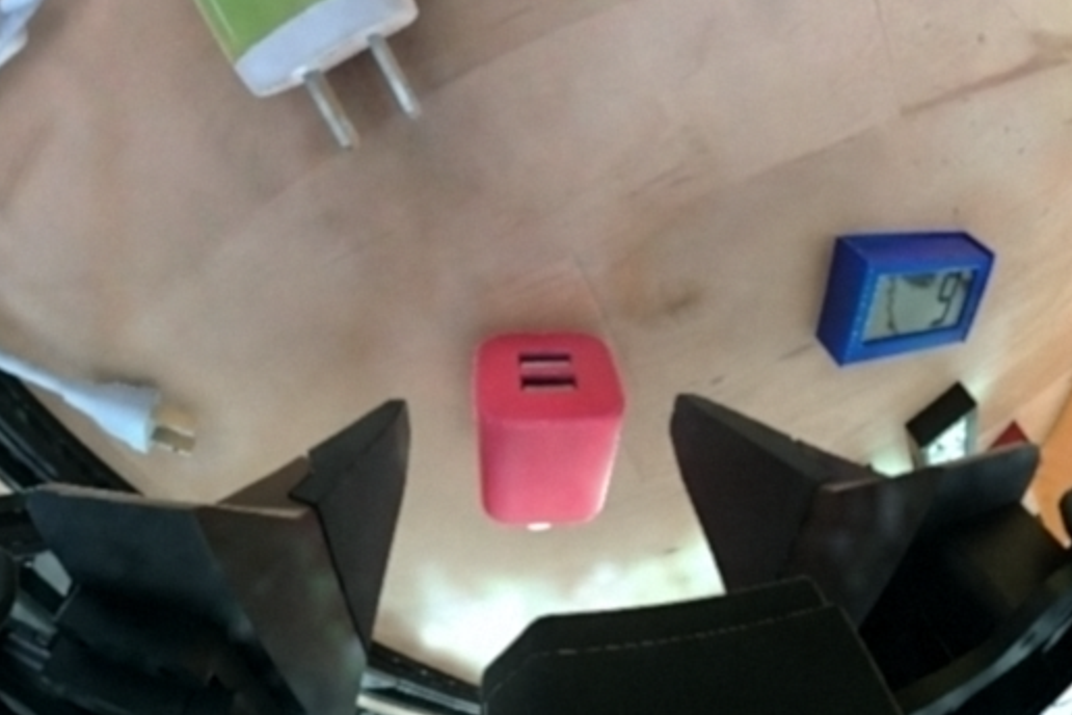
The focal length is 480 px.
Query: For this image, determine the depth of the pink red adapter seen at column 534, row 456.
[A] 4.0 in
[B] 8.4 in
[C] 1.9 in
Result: [A]
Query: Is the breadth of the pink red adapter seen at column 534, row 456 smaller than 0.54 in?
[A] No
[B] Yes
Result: [A]
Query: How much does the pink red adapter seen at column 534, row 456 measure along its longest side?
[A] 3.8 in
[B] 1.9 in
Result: [B]
